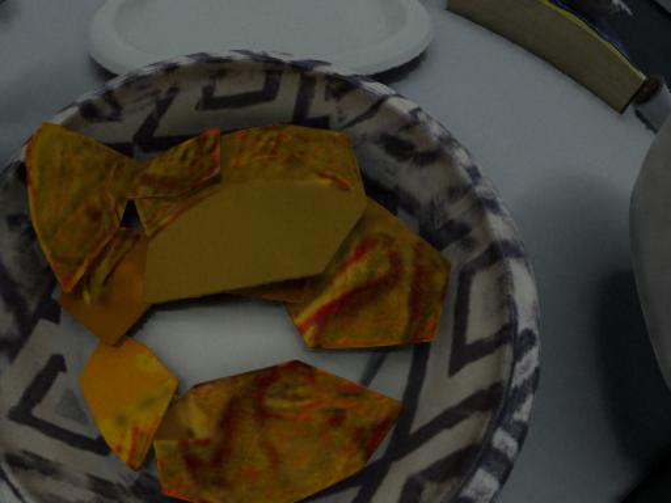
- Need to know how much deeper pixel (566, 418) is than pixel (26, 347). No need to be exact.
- ~3 cm
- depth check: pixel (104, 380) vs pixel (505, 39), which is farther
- pixel (505, 39)
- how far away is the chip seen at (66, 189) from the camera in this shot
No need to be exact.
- ~7 cm
